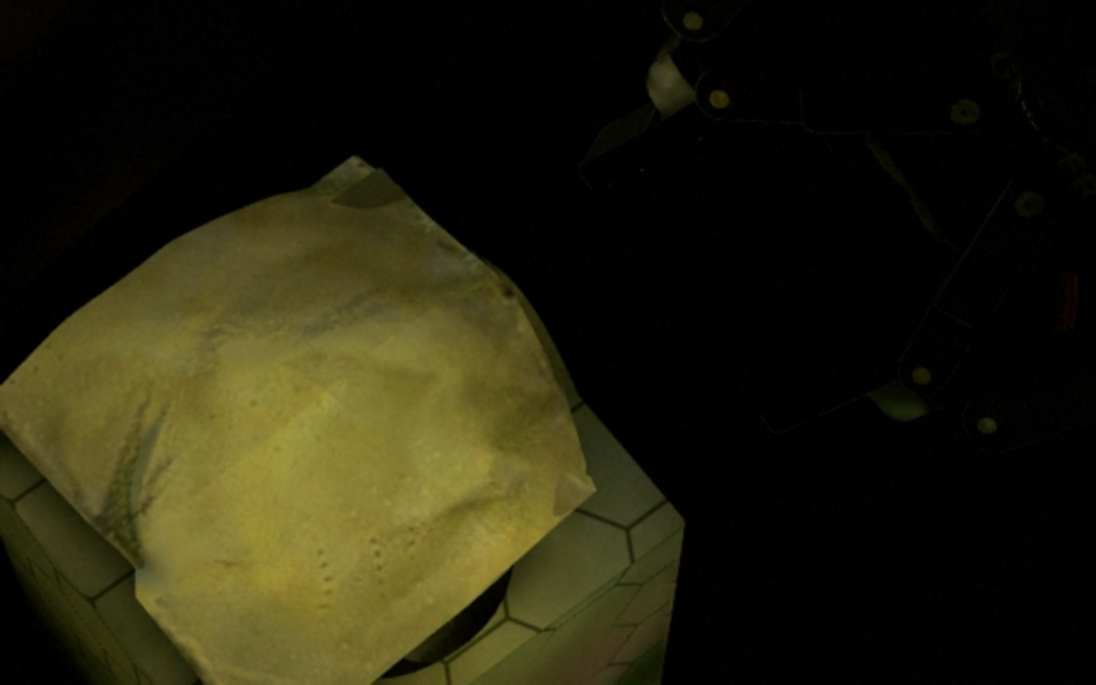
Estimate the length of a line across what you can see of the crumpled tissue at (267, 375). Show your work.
Physical span: about 10.6 cm
Edge pixels: (163, 246), (458, 612)
Apparent span = sqrt((458 - 163)^2 + (612 - 246)^2) = 470 px
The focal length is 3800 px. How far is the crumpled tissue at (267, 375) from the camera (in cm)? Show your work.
Distance = focal length * physical span / apparent span = 3800 * 10.6 / 470 = 85.7 cm
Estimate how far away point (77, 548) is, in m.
0.814
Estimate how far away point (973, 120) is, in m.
0.825
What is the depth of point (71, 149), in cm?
123.9
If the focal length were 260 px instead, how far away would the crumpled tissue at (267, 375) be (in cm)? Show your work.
Distance = focal length * physical span / apparent span = 260 * 10.6 / 470 = 5.9 cm
